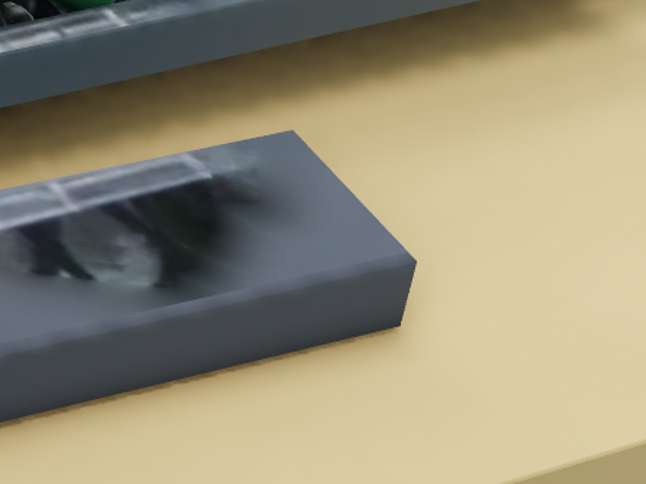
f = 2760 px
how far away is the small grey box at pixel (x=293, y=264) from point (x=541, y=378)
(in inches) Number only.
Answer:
2.6
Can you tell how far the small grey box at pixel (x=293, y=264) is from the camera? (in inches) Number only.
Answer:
24.5
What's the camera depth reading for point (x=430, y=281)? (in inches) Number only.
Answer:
26.3
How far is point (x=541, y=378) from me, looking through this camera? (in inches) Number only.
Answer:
25.3
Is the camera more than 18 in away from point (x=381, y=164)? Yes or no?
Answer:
yes
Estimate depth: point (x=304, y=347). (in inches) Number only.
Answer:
24.9
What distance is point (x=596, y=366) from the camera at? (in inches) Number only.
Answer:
25.7
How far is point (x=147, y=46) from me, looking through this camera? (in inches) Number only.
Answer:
26.0
